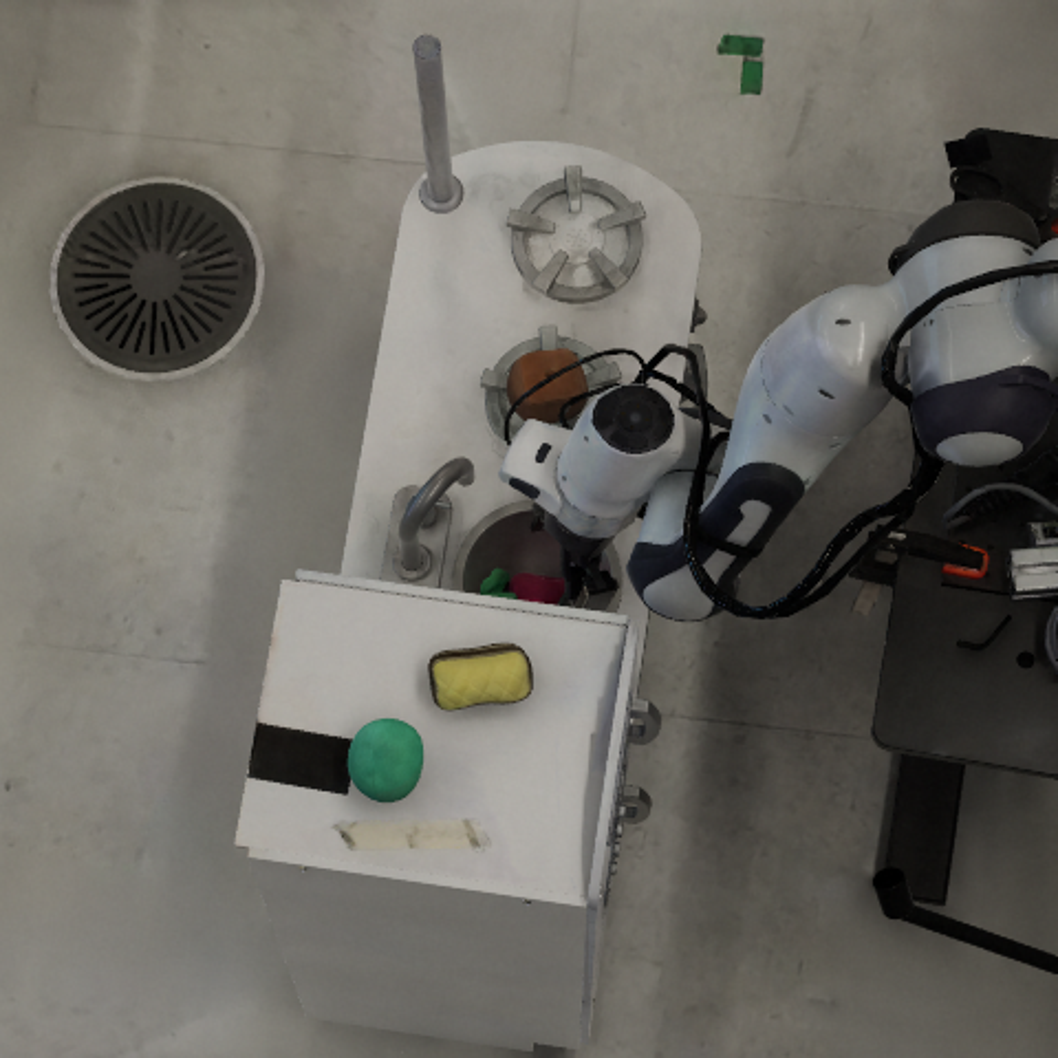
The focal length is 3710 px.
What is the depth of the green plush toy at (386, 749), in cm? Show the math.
Real span: about 7.0 cm
Edges: (386, 718), (386, 801)
Apparent span = 801 - 718 = 83 px
Depth = focal length * real span / apparent span = 3710 * 7.0 / 83 = 312.9 cm
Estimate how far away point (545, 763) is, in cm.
315.3
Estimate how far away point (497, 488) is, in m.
3.62
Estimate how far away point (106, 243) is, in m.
4.19
